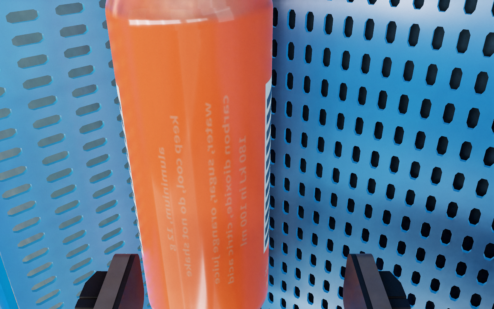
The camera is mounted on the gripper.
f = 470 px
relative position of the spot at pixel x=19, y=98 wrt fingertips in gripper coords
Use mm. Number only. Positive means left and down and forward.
[79, -45, 40]
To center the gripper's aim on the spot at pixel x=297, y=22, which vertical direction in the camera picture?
up
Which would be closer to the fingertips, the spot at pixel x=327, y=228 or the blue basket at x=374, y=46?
spot at pixel x=327, y=228
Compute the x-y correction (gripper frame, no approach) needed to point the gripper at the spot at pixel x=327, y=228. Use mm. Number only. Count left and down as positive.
[-36, 20]
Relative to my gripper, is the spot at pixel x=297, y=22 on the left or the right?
right
